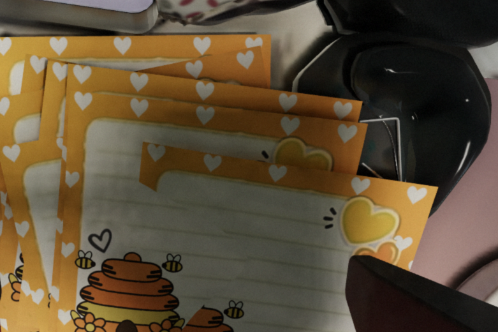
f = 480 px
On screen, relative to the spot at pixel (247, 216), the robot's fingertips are lower.
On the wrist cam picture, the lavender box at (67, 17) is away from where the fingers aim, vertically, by 0.06 m up.
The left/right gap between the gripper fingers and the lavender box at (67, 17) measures 0.04 m left.
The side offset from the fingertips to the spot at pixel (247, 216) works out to 0.02 m right.
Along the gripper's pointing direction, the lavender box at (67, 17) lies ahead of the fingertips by 0.08 m.
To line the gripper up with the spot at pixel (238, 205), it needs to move 0.02 m right.
